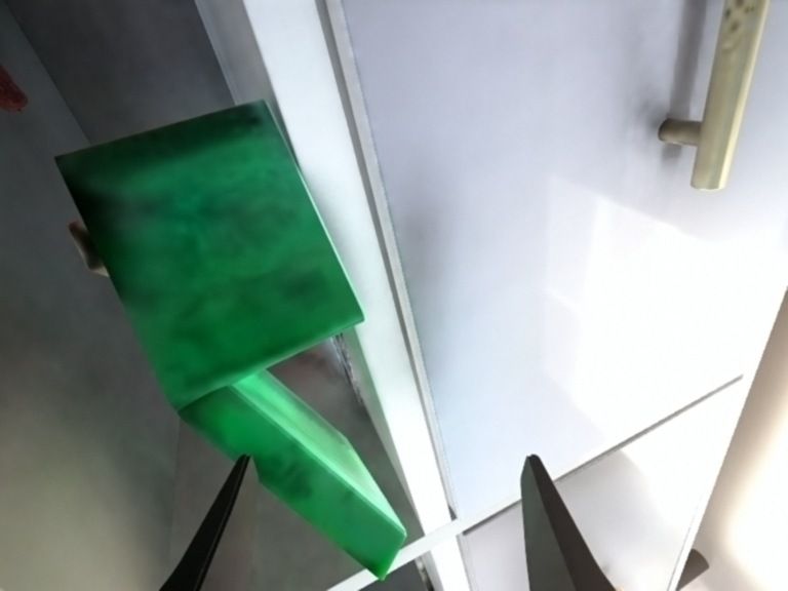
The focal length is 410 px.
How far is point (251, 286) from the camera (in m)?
0.126
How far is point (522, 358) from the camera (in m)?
0.214
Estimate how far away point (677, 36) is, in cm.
16.0
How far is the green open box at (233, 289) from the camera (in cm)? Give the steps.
Real size: about 14.6 cm
Edge pixels: (159, 127), (361, 565)
Apparent size = sqrt((361 - 159)^2 + (565 - 127)^2) = 482 px
Depth = focal length * real size / apparent size = 410 * 14.6 / 482 = 12.4 cm
